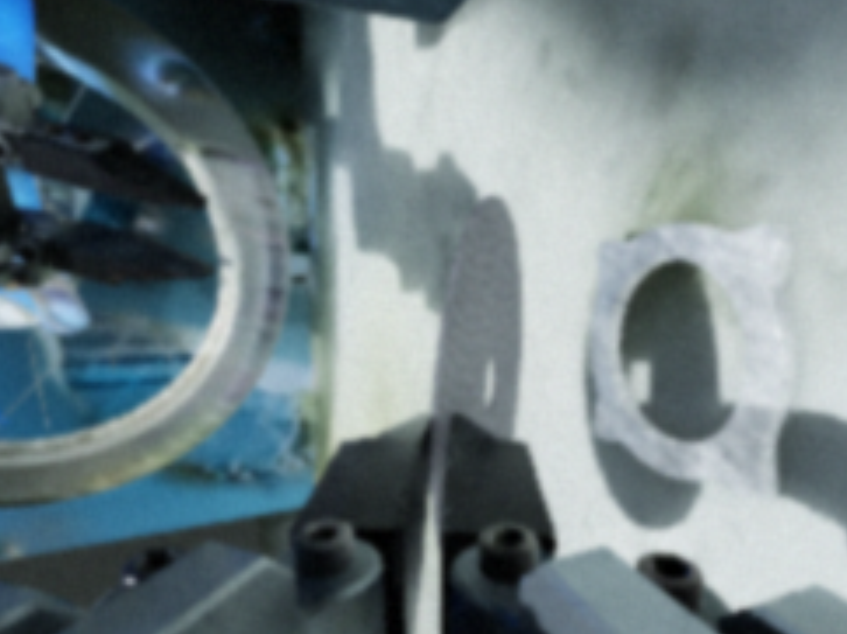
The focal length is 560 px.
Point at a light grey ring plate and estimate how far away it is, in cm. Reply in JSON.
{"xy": [761, 411], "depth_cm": 15.0}
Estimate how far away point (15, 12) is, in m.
0.448
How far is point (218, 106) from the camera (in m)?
0.587
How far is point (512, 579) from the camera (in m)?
0.047
